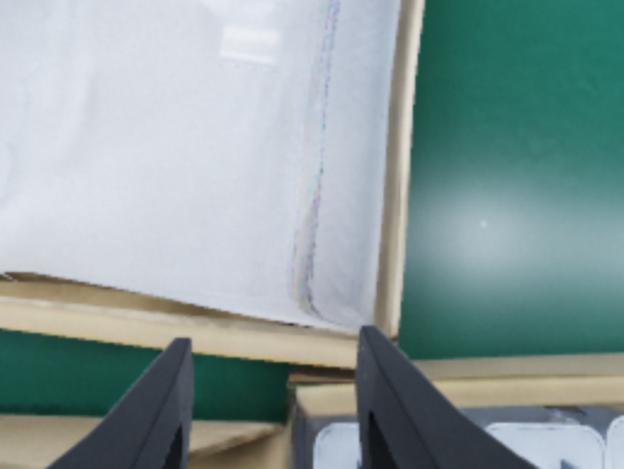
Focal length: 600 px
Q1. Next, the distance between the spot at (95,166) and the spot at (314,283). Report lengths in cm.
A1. Roughly 10.1 centimeters in a straight line.

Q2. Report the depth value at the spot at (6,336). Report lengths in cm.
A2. It's roughly 23.7 centimeters from the lens.

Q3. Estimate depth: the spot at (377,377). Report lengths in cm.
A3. 9.6 centimeters from the camera.

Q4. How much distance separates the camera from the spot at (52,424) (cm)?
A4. I'd estimate 17.8 centimeters.

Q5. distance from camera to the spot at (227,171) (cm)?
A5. Approximately 24.6 centimeters.

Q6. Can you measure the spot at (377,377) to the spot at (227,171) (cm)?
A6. About 16.4 centimeters, straight-line.

